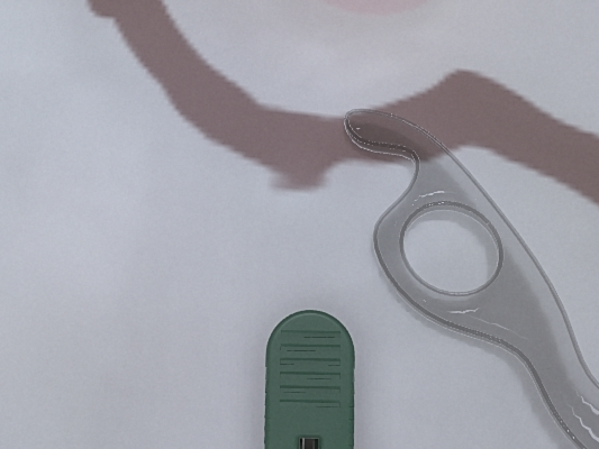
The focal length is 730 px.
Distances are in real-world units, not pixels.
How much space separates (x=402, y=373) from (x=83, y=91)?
0.243ft

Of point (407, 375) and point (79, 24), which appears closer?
point (407, 375)

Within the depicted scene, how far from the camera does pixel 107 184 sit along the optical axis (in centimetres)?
12.3

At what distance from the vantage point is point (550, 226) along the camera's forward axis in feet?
0.399

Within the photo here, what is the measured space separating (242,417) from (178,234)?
31 mm

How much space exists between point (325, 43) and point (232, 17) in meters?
0.018

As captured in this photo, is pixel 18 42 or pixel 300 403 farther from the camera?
pixel 18 42

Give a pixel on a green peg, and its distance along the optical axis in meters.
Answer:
(325, 365), 0.087 meters

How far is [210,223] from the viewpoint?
12.0cm

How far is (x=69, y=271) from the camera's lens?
117 millimetres

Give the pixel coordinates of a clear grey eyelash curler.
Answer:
(508, 322)

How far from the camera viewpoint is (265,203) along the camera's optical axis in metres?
0.121

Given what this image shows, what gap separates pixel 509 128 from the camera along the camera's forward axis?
129 millimetres

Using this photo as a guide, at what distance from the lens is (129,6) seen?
137 mm

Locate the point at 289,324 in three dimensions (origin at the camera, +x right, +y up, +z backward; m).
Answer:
(-0.001, -0.012, -0.087)

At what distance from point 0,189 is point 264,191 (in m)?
0.045

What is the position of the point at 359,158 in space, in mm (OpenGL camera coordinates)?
(10, 11, -125)

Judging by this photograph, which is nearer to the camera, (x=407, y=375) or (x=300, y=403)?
(x=300, y=403)

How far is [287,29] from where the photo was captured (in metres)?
0.136
